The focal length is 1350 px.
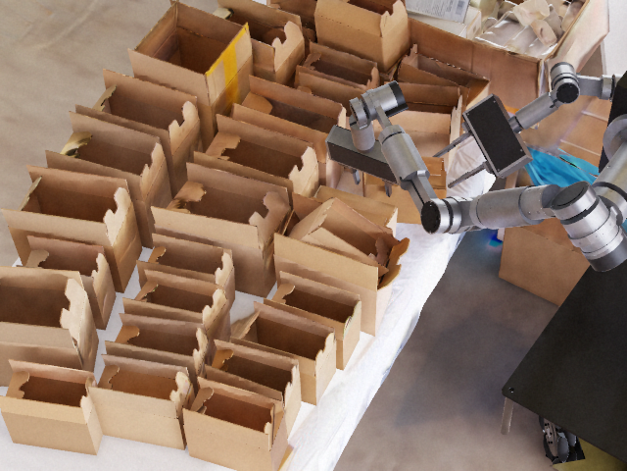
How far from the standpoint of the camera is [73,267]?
9.089ft

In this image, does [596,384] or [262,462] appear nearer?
[262,462]

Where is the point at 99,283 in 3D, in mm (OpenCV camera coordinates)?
(-428, 95, 2690)

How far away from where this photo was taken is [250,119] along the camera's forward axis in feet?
9.357

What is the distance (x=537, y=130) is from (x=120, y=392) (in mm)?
1391

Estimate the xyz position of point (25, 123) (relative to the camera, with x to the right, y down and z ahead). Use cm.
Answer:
(-85.1, -33.2, 398.8)

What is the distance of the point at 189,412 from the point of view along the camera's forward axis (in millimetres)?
2461

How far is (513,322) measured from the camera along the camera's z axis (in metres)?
3.502

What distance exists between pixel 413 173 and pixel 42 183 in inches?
32.26

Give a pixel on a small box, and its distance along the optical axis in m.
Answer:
(65,396), 2.611 m

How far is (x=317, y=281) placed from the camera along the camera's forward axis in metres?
2.684

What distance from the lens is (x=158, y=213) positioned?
105.89 inches

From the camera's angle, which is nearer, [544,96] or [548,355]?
[544,96]

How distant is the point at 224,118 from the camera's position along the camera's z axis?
2831mm

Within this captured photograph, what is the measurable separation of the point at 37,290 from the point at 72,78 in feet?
5.179

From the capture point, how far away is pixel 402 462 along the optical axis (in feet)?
10.704

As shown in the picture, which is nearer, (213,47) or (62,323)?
(62,323)

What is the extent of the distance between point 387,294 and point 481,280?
2.868 feet
